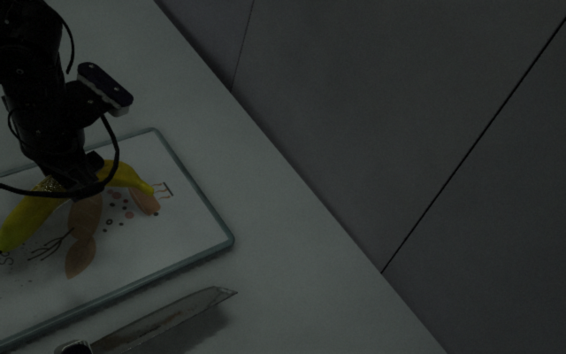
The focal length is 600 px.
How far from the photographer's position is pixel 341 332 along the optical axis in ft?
2.433

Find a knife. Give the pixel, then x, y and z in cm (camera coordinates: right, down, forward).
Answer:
[194, 305], at (-10.0, 14.5, 67.0)

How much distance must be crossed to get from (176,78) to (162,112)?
0.277ft

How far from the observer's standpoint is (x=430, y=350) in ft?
2.478

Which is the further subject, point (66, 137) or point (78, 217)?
point (78, 217)

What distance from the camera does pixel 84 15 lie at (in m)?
1.006

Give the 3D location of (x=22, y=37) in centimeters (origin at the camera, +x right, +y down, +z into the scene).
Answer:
(-22.3, -11.9, 51.0)

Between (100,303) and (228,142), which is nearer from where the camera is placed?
(100,303)

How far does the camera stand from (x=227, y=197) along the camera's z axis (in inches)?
32.78

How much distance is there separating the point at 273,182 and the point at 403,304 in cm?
25.0

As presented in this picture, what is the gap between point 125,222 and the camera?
75.2cm

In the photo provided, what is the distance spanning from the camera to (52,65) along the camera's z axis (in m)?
0.530

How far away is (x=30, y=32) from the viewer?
0.514 meters

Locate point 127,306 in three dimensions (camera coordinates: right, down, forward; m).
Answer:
(-0.181, 0.151, 0.695)

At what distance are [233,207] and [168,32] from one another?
0.381 metres

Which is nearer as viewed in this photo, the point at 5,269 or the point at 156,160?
the point at 5,269

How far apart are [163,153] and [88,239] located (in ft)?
0.568

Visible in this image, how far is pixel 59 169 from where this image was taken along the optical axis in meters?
0.632
